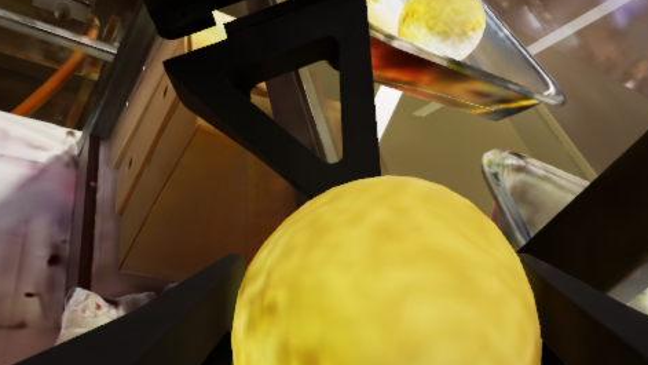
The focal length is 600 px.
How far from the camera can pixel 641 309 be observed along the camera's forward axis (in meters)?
0.33

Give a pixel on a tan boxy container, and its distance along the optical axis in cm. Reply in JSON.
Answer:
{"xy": [131, 167], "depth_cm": 60.8}

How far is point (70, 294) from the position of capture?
453mm

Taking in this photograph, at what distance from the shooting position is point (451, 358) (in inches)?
3.08

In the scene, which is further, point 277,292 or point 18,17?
point 18,17

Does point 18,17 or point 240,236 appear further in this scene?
point 18,17

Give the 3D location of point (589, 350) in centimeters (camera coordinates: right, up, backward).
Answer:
(3.3, -2.1, -7.4)

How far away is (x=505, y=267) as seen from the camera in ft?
0.29

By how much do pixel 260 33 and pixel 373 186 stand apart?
0.360ft

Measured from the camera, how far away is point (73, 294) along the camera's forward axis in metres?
0.45

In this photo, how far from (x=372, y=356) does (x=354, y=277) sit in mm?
10

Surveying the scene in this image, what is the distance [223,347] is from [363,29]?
0.386 ft

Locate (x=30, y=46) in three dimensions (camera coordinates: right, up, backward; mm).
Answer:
(-629, 293, -1335)

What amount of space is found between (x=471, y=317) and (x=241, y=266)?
45mm

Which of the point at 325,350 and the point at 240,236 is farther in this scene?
the point at 240,236

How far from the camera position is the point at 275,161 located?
6.48 inches

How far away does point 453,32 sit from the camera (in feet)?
1.24

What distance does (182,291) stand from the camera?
0.09 meters
